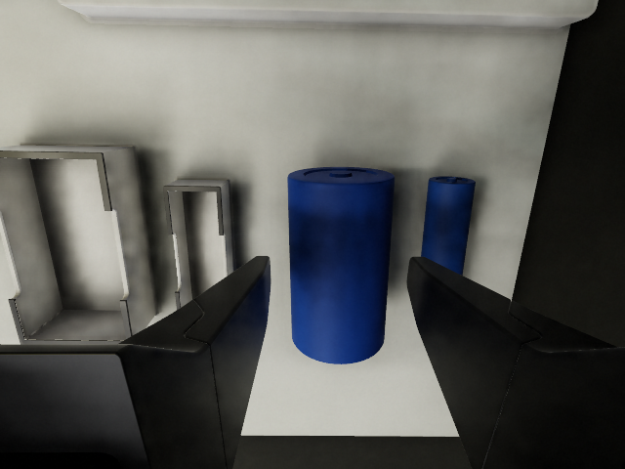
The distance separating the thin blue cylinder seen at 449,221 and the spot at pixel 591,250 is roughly 2.9 inches.
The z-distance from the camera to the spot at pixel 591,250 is 5.7 inches.
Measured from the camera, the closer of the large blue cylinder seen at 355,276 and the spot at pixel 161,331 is the spot at pixel 161,331.
